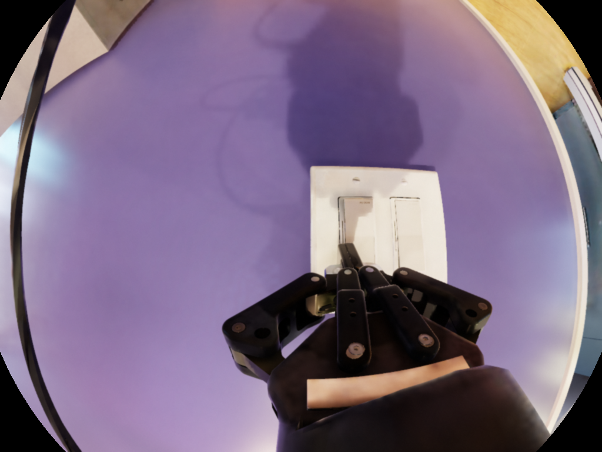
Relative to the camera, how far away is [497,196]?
190 millimetres

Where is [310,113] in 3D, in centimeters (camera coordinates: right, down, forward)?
(0.9, -11.3, 20.8)

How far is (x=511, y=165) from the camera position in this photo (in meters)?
0.198

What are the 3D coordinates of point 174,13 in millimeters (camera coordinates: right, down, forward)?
(-274, -462, 274)

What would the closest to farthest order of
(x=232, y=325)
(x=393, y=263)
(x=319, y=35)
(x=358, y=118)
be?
(x=232, y=325)
(x=393, y=263)
(x=358, y=118)
(x=319, y=35)

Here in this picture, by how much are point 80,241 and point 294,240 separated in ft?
0.914

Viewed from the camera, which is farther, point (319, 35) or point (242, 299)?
point (319, 35)

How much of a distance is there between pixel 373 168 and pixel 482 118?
0.678 ft

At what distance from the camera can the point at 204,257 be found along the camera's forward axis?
0.184 metres

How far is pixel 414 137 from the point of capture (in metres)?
0.202

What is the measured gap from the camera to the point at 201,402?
0.520 ft

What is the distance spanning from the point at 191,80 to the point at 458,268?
37.4 cm

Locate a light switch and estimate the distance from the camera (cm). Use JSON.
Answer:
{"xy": [414, 241], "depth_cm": 17.6}

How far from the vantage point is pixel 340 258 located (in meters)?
0.150

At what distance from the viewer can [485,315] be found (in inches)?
2.82

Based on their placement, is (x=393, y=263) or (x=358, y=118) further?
(x=358, y=118)

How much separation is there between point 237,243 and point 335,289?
0.104 metres

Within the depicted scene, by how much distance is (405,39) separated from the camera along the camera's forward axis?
236mm
